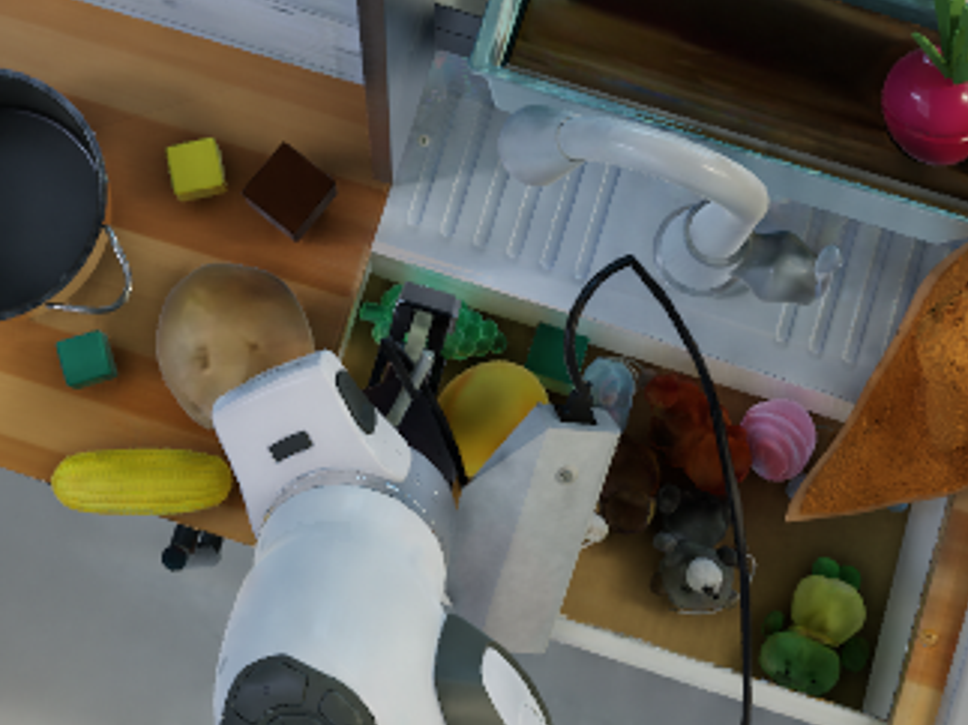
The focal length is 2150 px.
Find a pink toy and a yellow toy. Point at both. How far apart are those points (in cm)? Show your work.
Pink toy: at (774, 435), depth ~ 116.6 cm
Yellow toy: at (178, 468), depth ~ 108.1 cm
Difference in the image plane ~ 31.4 cm
Depth difference = 116.6 - 108.1 = 8.5 cm
Distance = sqrt(difference in the image plane**2 + depth difference**2) = sqrt(31.4**2 + 8.5**2) = 32.5 cm
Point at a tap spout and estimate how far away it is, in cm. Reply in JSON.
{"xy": [540, 148], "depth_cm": 96.4}
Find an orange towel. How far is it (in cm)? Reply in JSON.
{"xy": [951, 361], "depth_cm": 94.8}
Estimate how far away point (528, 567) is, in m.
1.027
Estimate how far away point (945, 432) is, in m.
1.043
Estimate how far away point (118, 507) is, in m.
1.082
